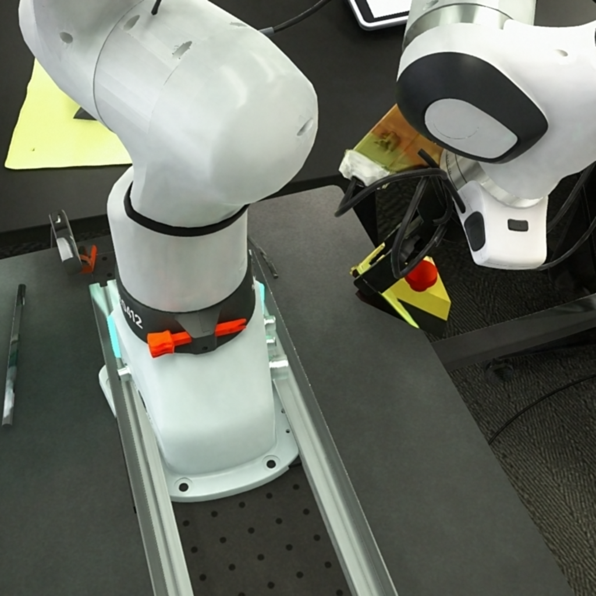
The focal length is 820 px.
Depth reading at the point at (226, 103)? (Unit: m)
=> about 0.480 m
Find the depth of the point at (499, 369). (Unit: m)
=> about 1.825 m
How far does the point at (120, 132) lie from the point of view of this shot? (Unit: m)
=> about 0.544 m
Work out how far the point at (368, 84) is from the camera's viewpoint. (Unit: m)
=> about 1.368 m
Give me the range from the camera to the point at (236, 409). (Unit: m)
=> about 0.706 m
